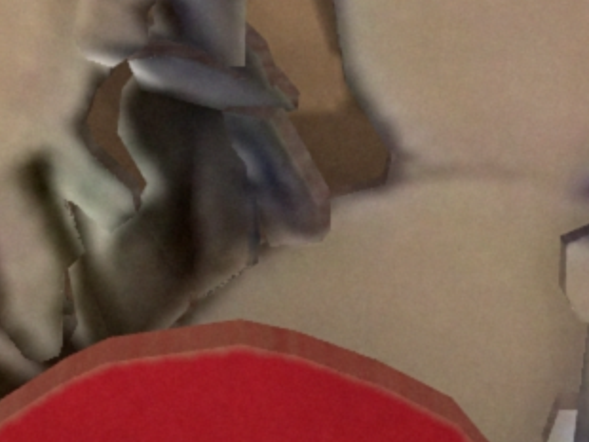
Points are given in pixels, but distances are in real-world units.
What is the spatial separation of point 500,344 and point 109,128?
0.05 metres

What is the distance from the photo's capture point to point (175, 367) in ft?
0.34

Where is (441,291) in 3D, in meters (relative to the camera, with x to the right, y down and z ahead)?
(0.017, 0.008, 0.156)

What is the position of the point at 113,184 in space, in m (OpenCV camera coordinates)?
(-0.019, -0.004, 0.141)

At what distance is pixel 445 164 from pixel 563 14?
0.02 m

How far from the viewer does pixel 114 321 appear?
0.478 feet

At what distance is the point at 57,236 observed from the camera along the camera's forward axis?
0.14 m

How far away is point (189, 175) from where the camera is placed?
5.68 inches

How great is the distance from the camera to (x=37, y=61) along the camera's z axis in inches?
5.31

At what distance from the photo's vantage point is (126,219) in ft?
0.47

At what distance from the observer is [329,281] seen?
0.505ft

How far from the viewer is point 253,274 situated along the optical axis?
0.500 ft

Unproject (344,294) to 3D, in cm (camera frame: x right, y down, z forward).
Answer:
(0.6, 0.9, 15.5)

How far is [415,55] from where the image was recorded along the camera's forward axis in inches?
5.62
